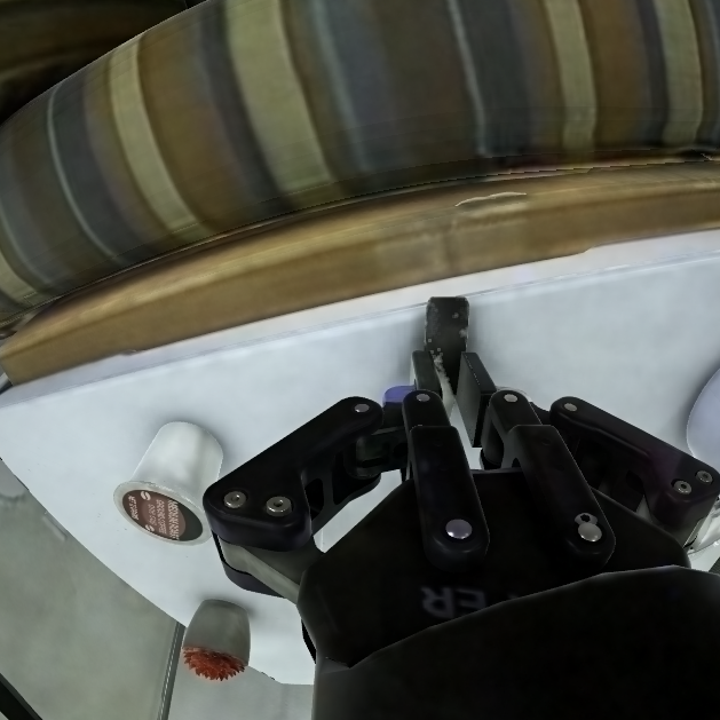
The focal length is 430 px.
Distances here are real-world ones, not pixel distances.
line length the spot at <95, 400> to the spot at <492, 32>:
25.9 cm
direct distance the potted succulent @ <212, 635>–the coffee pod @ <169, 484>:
22.3 cm
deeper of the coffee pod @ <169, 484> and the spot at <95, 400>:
The spot at <95, 400>
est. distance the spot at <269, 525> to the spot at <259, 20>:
18.9 cm
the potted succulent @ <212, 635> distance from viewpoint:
29.0 cm
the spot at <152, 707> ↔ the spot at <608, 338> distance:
108.6 cm
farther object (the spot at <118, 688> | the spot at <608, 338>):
The spot at <118, 688>
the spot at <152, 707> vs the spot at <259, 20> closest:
The spot at <259, 20>
